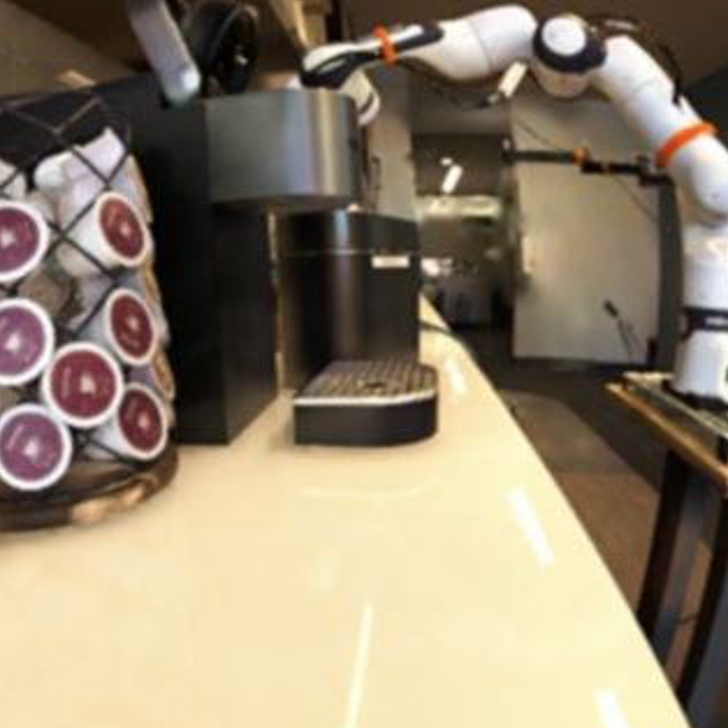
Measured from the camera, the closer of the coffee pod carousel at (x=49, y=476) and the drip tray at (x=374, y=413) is the coffee pod carousel.
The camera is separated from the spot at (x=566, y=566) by 29 cm.
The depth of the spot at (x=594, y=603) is 25 cm.
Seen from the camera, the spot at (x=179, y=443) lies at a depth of 50 cm.
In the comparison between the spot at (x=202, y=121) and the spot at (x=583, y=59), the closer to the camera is the spot at (x=202, y=121).
